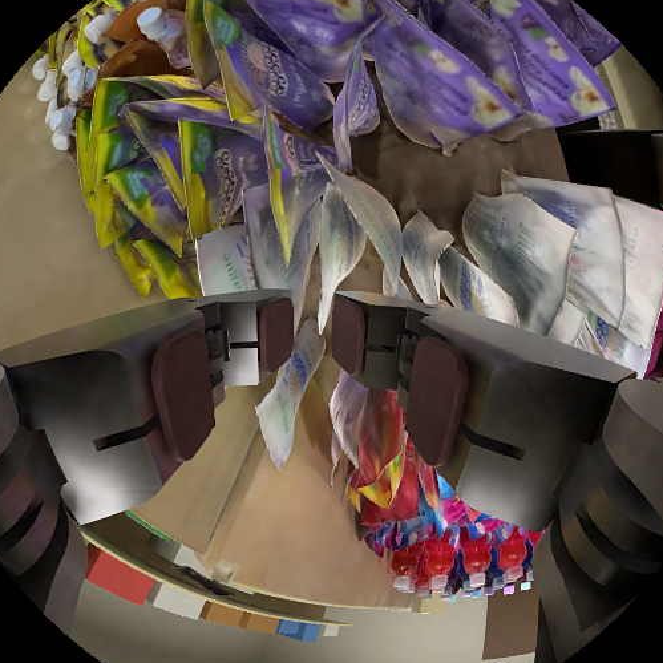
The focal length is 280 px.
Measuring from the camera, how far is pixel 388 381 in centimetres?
10.6

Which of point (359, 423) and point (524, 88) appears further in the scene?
point (359, 423)

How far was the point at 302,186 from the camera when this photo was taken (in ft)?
0.601

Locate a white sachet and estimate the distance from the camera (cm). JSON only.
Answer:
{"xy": [302, 366], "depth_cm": 33.8}

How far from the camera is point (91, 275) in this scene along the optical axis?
16.9cm

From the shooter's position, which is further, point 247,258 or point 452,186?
point 452,186

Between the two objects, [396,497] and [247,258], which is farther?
[396,497]

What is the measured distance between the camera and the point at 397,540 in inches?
15.24

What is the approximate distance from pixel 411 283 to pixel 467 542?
1.663 ft

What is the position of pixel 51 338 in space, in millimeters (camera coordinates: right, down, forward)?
(-59, 2, 38)

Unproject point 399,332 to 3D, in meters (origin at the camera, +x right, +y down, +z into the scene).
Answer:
(0.025, 0.001, 0.101)

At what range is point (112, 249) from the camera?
0.193 m

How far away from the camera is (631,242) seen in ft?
0.364

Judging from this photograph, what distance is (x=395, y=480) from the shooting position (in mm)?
265

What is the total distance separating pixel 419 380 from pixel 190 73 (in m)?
0.315

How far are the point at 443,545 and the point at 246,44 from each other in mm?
742

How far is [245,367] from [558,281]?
0.165 m

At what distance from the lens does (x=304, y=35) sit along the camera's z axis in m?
0.116

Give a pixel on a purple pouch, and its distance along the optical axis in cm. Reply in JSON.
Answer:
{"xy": [425, 89], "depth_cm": 11.6}
